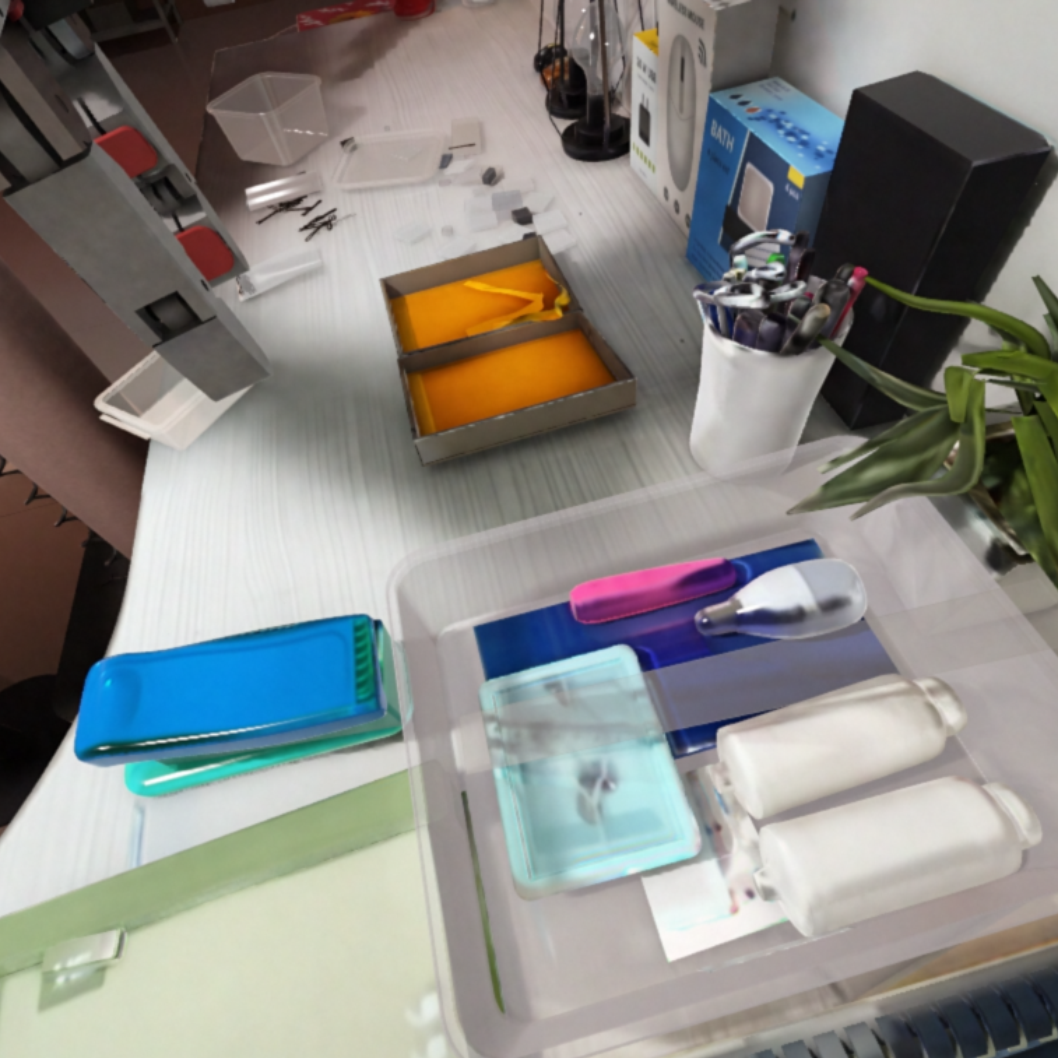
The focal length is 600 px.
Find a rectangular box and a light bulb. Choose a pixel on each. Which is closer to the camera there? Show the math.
Rectangular box: at (526, 334), depth ≈ 55.1 cm
Light bulb: at (802, 597), depth ≈ 34.0 cm
Compare the depths: 34.0 < 55.1
Answer: light bulb
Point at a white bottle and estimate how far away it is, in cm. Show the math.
Location: (797, 752)
Edges: (712, 782), (960, 700)
Apparent size = sqrt((960 - 712)^2 + (782 - 700)^2) = 261 px
Physical size ≈ 13.4 cm
Distance from the camera = focal length * physical size / apparent size = 600 * 13.4 / 261 = 30.8 cm
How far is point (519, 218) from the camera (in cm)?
68.1
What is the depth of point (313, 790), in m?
0.36
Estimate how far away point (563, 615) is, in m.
0.39
